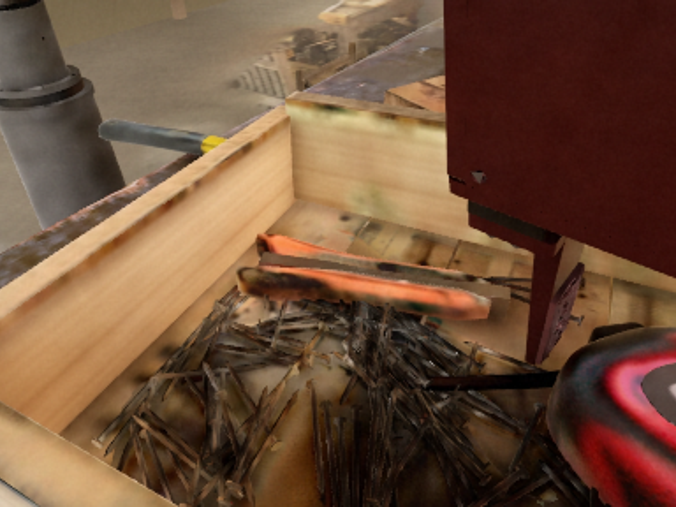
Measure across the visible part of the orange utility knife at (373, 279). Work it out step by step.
True span ≈ 12.7 cm
Edge pixels: (259, 265), (510, 297)
Apparent span = √((510 - 259)² + (297 - 265)²) = 253 px
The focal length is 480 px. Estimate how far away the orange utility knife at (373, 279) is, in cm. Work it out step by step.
Depth = focal length · true span / apparent span = 480 · 12.7 / 253 = 24.1 cm
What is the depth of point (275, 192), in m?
0.306
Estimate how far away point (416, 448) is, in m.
0.183
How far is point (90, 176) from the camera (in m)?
0.813
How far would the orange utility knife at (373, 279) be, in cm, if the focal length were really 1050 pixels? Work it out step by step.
Depth = focal length · true span / apparent span = 1050 · 12.7 / 253 = 52.7 cm
